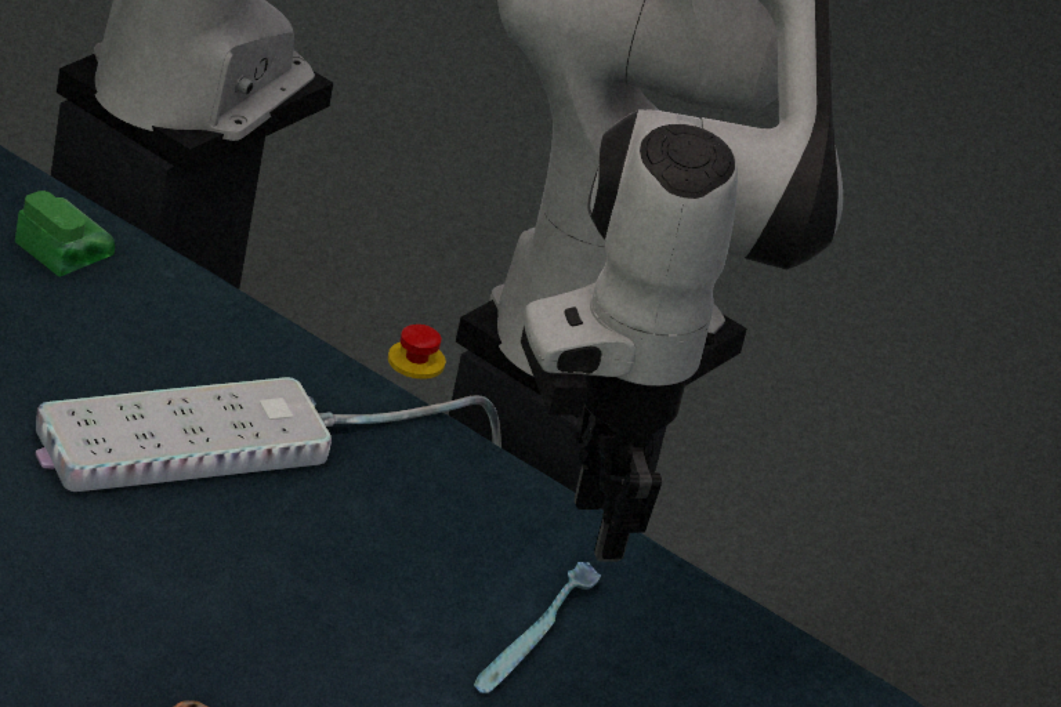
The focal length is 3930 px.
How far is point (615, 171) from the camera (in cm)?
285.9
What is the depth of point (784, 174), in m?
2.873
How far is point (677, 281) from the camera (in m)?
2.810
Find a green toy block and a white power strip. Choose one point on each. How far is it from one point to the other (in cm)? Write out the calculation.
Green toy block: at (42, 221), depth ≈ 346.5 cm
White power strip: at (183, 438), depth ≈ 325.4 cm
Gap across the image ≈ 22.5 cm
Depth gap = 346.5 − 325.4 = 21.1 cm
Straight-line distance = √(gap across the image² + depth gap²) = √(22.5² + 21.1²) = 30.8 cm
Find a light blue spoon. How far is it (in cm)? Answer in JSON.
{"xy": [582, 580], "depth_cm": 321.7}
